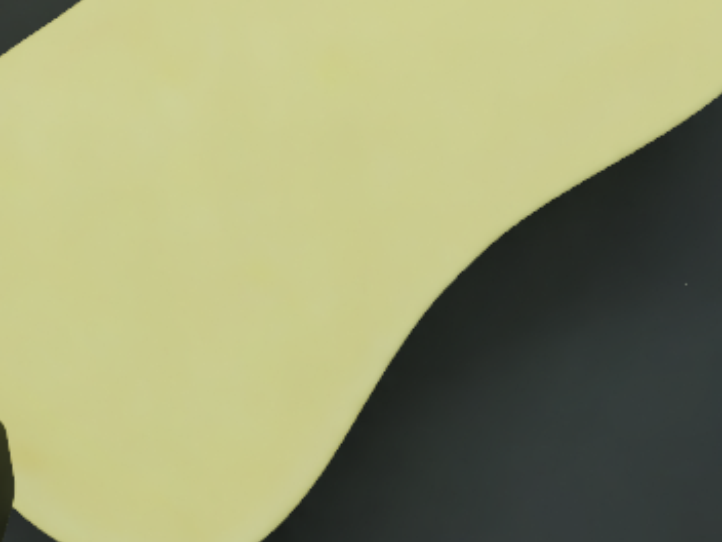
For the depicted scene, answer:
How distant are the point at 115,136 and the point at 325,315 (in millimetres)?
61

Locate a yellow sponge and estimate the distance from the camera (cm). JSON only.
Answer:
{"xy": [144, 274], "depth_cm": 20.5}

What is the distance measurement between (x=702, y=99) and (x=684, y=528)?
134 mm

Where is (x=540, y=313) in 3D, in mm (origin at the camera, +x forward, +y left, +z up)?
(272, -51, -12)

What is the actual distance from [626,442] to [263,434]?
0.393 feet

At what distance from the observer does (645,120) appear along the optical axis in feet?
0.67

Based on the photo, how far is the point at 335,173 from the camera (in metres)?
0.20

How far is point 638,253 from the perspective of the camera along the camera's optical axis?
27.1cm

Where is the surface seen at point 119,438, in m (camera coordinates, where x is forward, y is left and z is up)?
(0.207, 0.055, -0.038)

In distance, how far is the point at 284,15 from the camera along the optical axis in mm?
202

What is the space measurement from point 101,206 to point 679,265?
0.16 metres

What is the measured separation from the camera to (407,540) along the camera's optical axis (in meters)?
0.28

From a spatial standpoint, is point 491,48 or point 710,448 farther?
point 710,448

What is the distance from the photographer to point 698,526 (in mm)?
276

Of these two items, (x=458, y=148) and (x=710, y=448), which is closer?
(x=458, y=148)

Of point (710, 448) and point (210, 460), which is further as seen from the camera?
point (710, 448)

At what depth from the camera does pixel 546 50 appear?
20.3 centimetres

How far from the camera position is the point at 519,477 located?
0.27 metres
